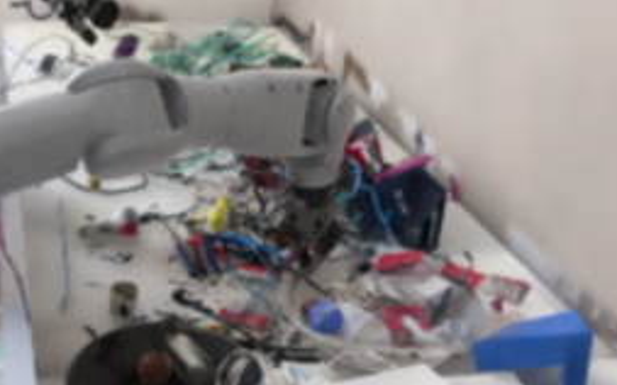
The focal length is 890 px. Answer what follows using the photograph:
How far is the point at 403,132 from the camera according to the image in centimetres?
193.8

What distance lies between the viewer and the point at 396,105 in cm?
196.7

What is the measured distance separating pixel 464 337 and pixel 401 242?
35.8cm

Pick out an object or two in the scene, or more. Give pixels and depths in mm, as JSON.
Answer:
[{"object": "blue carton", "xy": [554, 335], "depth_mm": 1154}, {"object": "red white packaging", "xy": [415, 317], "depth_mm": 1247}]

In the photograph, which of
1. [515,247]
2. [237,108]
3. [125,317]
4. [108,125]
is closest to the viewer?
[108,125]

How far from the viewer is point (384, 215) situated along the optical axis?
58.96 inches

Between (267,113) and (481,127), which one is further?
(481,127)

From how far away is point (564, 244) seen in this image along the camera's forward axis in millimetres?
1414

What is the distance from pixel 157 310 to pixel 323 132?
366mm

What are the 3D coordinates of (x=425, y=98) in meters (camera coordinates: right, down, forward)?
(0.233, -0.187, 1.836)

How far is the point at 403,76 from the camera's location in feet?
6.323

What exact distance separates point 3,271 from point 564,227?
2.039 m

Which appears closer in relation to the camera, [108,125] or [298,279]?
[108,125]

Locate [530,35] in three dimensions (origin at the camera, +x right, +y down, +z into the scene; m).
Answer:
(0.353, -0.250, 1.484)

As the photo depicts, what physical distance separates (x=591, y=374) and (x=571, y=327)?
13.0 centimetres

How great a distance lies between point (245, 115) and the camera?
102.5 centimetres

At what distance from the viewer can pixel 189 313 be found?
128.3 cm

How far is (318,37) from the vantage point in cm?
240.6
